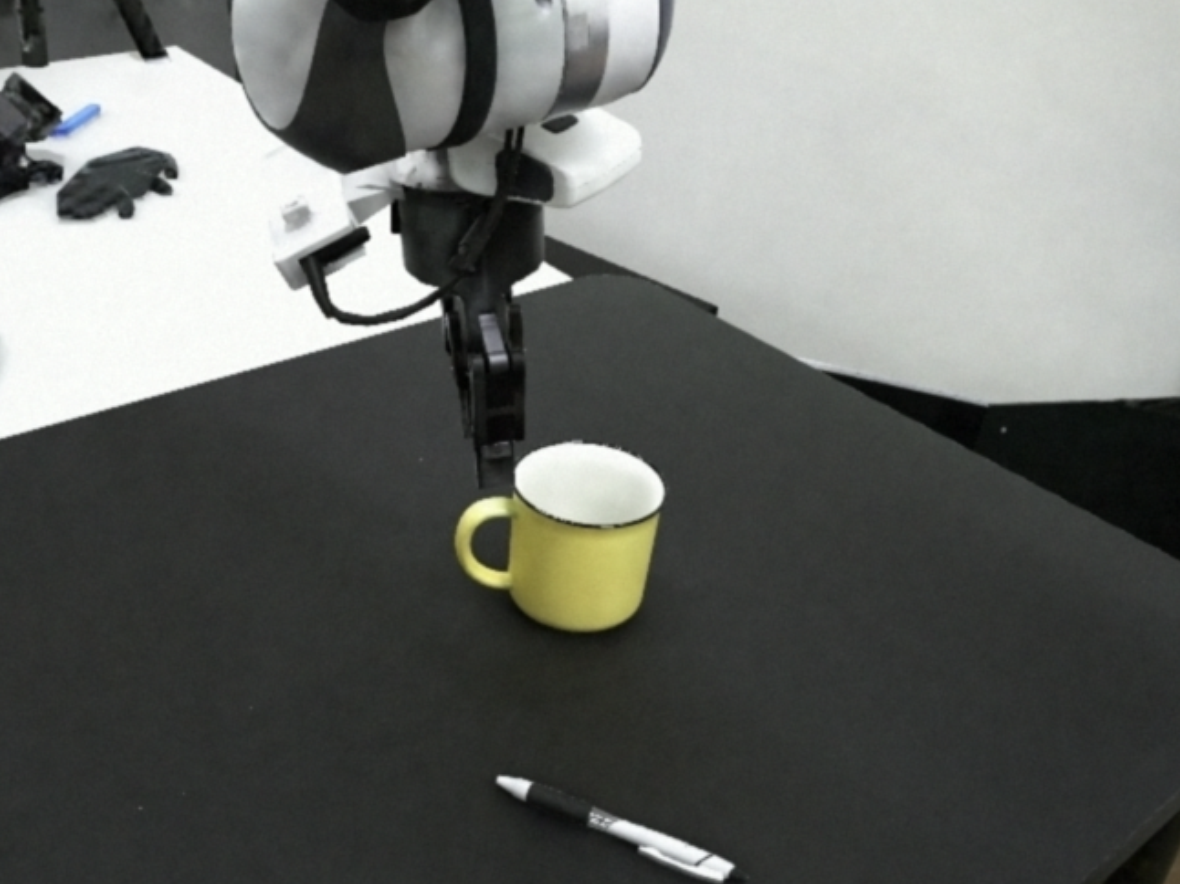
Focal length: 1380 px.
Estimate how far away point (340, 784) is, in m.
0.721
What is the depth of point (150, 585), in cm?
84.6
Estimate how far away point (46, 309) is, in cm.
119.3
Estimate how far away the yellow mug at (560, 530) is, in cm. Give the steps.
Physical size ≈ 11.2 cm
Opposite edges: (469, 507), (650, 553)
Size in pixels = √((650 − 469)² + (553 − 507)²) = 187 px
Distance from the camera = focal length × physical size / size in pixels = 1380 × 11.2 / 187 = 82.7 cm
